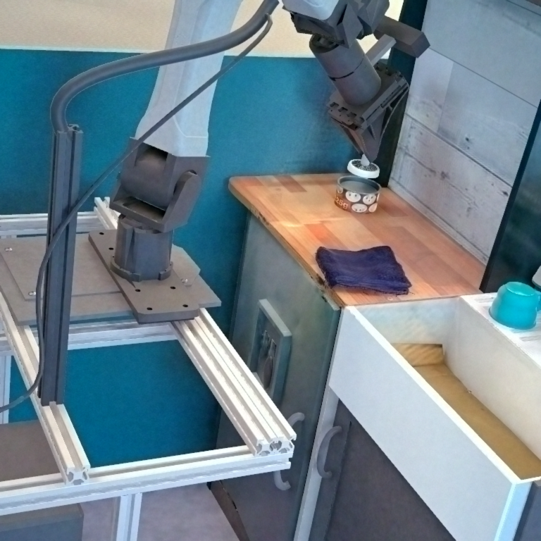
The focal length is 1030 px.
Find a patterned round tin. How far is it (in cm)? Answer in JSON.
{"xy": [358, 191], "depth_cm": 144.9}
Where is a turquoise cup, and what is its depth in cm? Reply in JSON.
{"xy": [521, 298], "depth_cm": 121.2}
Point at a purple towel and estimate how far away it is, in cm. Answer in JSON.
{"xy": [339, 266], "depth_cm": 127.3}
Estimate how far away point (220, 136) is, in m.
1.484
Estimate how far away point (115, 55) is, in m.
1.362
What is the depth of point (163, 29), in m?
1.639
